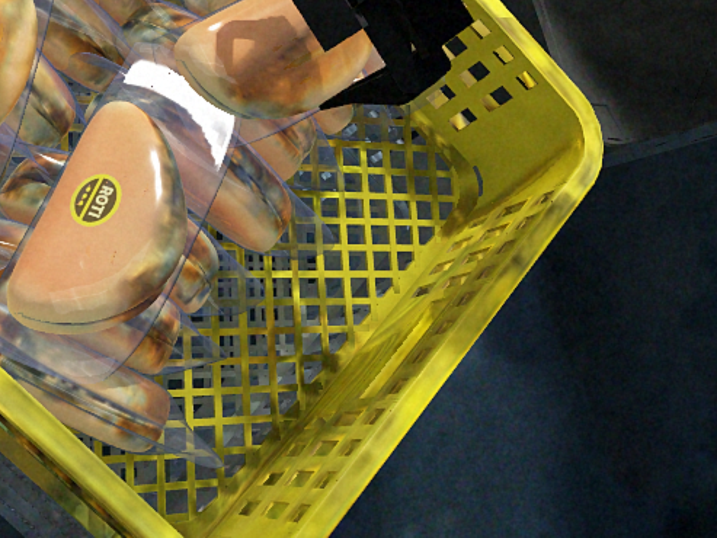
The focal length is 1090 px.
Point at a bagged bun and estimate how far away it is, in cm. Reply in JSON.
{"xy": [137, 192], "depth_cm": 62.5}
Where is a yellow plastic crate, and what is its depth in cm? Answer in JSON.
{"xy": [387, 361], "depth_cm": 75.0}
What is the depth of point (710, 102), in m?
1.077
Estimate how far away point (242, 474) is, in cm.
75.1
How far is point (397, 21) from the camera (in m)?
0.590
